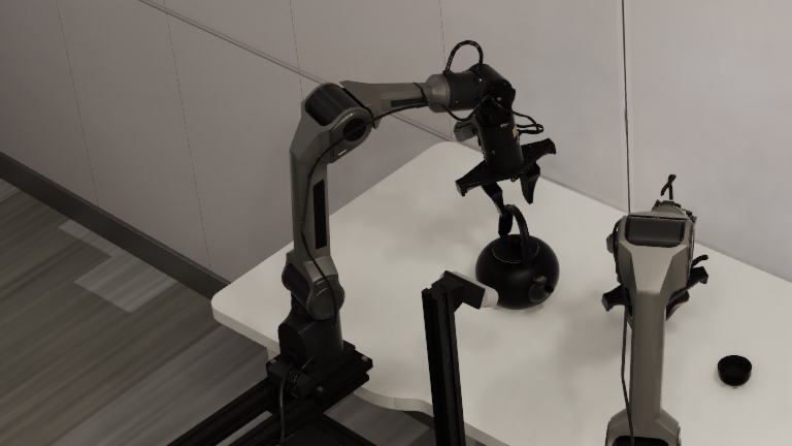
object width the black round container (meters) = 0.05
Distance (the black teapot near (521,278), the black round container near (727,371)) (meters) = 0.36
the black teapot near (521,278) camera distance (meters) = 3.25
